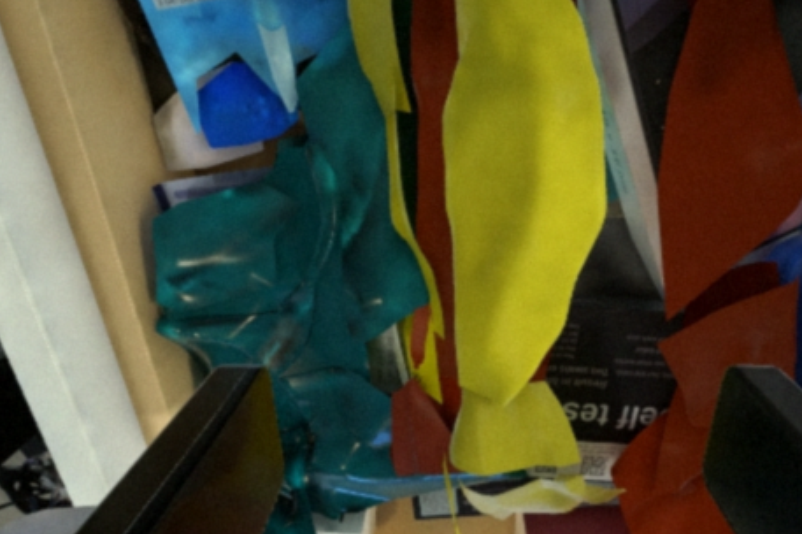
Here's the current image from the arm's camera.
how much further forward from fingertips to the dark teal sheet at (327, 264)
14.5 cm
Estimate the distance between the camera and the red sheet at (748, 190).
19.3 cm
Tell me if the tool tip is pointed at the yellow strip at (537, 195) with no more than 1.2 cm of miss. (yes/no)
No
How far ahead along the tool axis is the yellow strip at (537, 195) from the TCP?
7.0 cm
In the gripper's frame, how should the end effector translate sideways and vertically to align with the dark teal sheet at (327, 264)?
Left by 6.2 cm, down by 2.4 cm
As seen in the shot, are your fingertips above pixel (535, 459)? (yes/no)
Yes
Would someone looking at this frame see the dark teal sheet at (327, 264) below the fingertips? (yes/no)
No
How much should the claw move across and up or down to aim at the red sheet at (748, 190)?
Right by 9.9 cm, up by 1.2 cm
